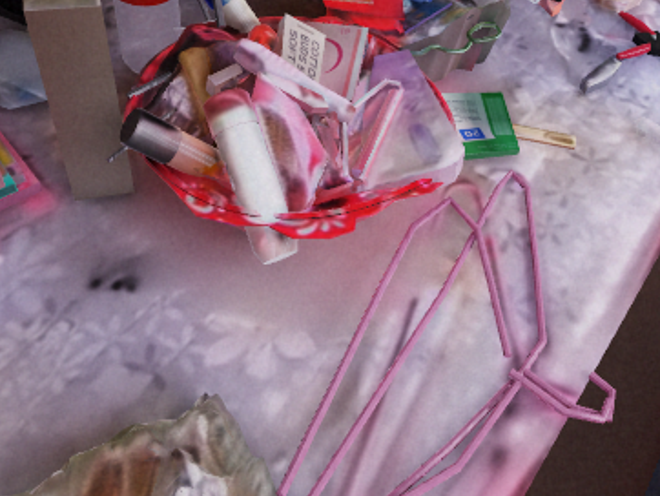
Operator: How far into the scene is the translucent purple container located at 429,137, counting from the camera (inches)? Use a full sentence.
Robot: From the viewpoint of this photo, the translucent purple container located at 429,137 is 27.1 in away.
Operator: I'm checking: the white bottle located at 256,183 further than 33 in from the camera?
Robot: No
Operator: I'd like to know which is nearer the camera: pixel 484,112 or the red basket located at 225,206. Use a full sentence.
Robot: Checking pixel 484,112 against the red basket located at 225,206, the one with less depth is the red basket located at 225,206.
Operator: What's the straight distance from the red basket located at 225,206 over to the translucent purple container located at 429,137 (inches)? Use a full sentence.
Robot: The straight-line distance between the red basket located at 225,206 and the translucent purple container located at 429,137 is 7.6 in.
